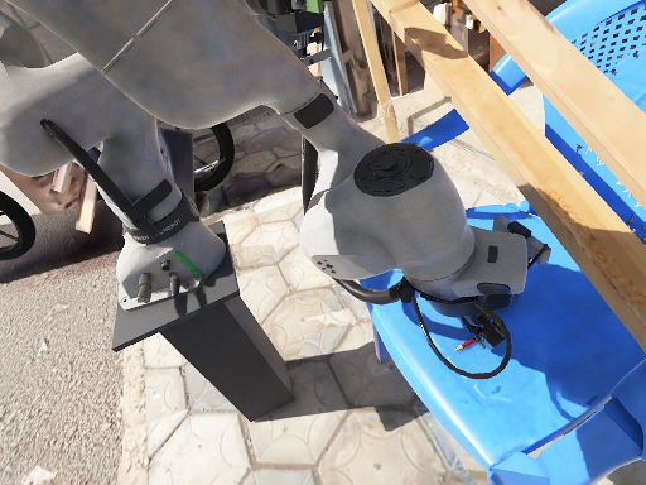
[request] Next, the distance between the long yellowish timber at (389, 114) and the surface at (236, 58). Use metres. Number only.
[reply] 1.422
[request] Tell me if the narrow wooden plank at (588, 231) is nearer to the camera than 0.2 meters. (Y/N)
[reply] N
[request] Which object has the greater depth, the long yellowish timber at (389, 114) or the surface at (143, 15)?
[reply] long yellowish timber at (389, 114)
